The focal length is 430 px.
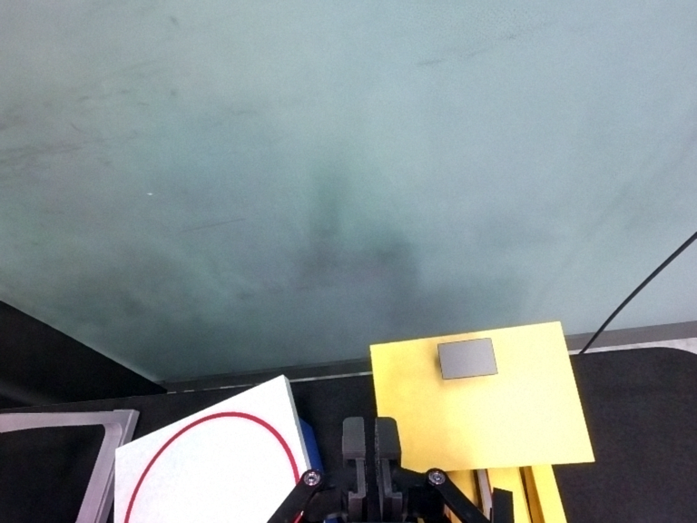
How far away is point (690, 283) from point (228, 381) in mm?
1170

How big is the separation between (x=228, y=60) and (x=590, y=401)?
1.592 feet

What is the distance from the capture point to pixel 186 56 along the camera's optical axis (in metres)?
0.453

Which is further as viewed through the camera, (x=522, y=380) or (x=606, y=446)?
(x=606, y=446)

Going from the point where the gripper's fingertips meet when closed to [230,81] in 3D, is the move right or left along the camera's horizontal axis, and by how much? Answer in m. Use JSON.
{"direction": "left", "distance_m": 0.140}

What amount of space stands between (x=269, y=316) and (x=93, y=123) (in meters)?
0.536

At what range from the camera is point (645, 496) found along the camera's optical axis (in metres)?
0.320

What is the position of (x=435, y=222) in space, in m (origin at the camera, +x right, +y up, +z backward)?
(0.140, 0.062, -0.688)

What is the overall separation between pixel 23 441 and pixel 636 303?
1.098 meters

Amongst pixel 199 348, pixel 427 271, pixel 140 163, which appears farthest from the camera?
pixel 199 348

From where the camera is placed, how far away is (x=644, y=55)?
0.459 metres

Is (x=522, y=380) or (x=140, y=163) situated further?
(x=140, y=163)

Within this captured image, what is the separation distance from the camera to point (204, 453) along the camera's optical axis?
325 millimetres

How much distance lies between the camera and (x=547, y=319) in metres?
0.980

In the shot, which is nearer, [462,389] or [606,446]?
[462,389]

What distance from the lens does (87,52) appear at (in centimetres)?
44.8

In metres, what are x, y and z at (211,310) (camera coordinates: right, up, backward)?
(-0.297, -0.108, -0.926)

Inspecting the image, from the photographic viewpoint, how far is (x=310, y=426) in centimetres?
41.6

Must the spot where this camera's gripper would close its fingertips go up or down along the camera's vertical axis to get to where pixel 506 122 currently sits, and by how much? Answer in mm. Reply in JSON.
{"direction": "up", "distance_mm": 240}

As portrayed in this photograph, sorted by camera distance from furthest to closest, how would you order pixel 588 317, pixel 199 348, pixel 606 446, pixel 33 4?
1. pixel 199 348
2. pixel 588 317
3. pixel 33 4
4. pixel 606 446

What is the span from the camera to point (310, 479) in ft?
0.442

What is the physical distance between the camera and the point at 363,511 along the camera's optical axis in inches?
5.28

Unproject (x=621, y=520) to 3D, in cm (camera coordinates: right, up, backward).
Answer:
(20.3, -19.2, -31.6)

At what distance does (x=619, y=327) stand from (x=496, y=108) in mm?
774

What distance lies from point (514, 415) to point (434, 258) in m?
0.578

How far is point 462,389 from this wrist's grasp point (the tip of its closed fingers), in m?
0.067

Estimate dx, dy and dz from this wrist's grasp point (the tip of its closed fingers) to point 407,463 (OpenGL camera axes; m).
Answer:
(0.021, -0.032, -0.042)
